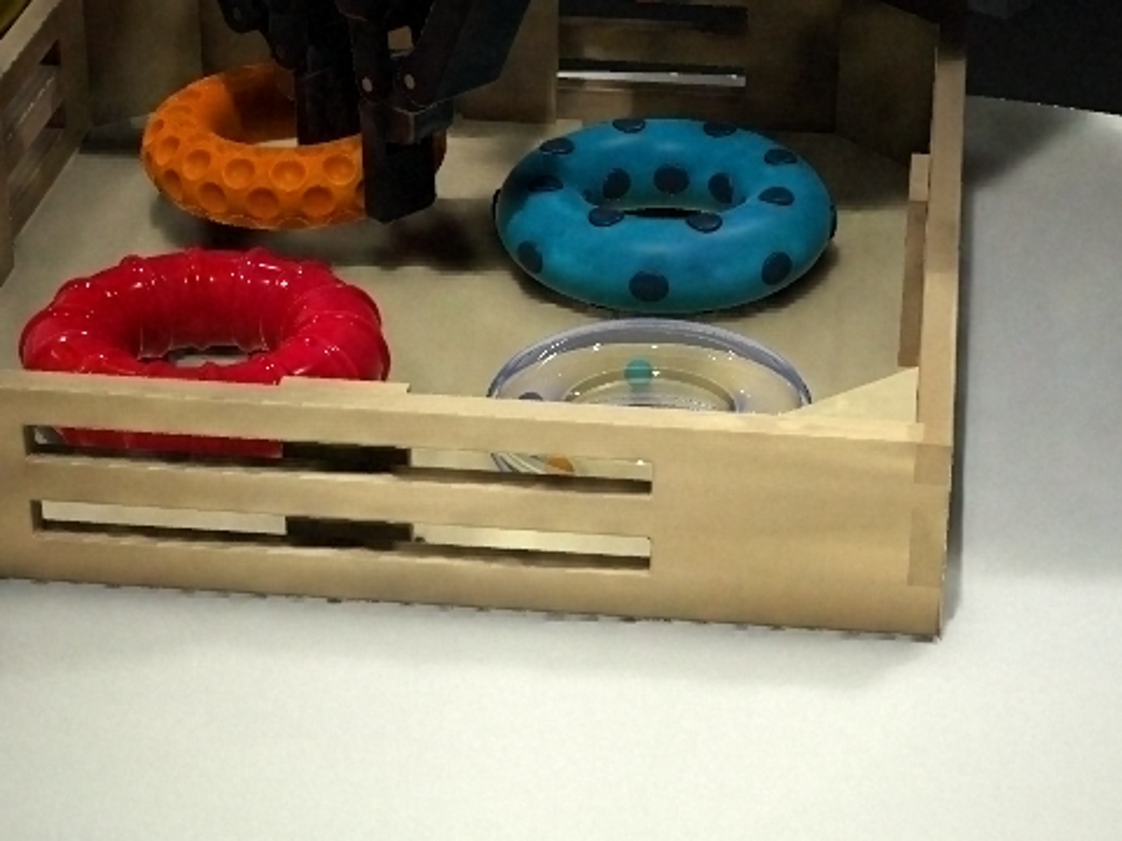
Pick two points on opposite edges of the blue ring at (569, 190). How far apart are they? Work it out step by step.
Actual span: about 9.9 cm
Edges: (491, 207), (836, 224)
Span in pixels = sqrt((836 - 491)^2 + (224 - 207)^2) = 345 px
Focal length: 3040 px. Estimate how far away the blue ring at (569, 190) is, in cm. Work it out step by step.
Depth = focal length * actual span / span in pixels = 3040 * 9.9 / 345 = 87.2 cm
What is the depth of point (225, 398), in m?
0.699
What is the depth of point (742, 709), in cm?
68.9
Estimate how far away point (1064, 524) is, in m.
0.765
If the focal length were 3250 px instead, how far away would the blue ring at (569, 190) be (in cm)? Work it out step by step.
Depth = focal length * actual span / span in pixels = 3250 * 9.9 / 345 = 93.3 cm
